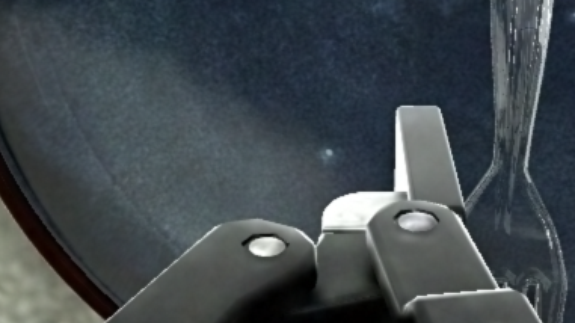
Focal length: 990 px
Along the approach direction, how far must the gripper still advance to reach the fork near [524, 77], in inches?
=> That'd be 0.9 in.
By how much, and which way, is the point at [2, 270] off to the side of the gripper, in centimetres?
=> Should be 11.4 cm to the left.
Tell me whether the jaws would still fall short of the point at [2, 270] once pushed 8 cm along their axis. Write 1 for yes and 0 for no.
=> 0
